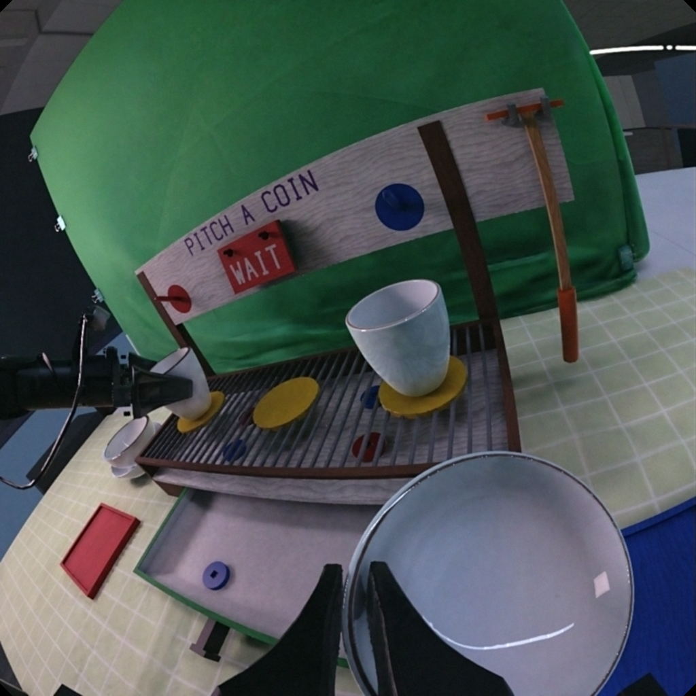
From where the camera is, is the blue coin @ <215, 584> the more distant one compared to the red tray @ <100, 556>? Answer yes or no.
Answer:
No.
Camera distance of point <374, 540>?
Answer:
10.5cm.
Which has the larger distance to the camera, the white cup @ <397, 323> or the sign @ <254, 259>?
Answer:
The sign.
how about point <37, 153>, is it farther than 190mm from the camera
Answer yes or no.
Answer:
Yes.
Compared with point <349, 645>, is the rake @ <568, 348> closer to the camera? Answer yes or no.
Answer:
No.
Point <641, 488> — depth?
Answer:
16.1cm.
